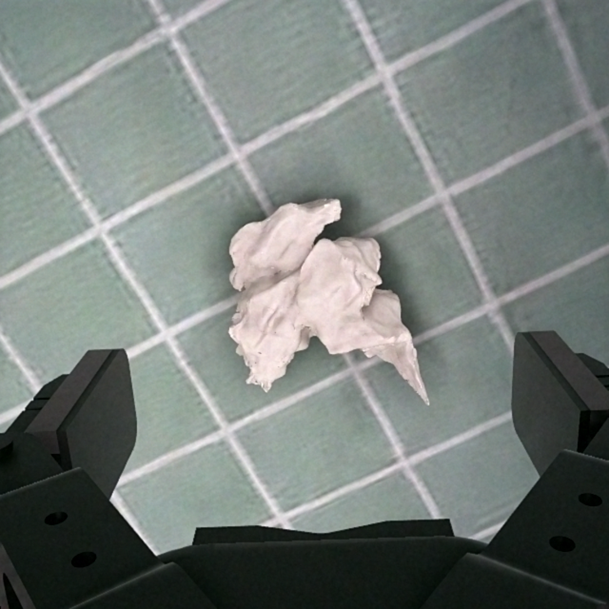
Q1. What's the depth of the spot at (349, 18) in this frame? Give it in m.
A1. 0.198 m.

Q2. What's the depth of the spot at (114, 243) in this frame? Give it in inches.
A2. 8.7 in.

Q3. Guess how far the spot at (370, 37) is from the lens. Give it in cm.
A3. 20.0 cm.

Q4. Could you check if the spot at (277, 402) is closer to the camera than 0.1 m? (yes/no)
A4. No.

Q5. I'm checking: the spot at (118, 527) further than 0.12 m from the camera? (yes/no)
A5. No.

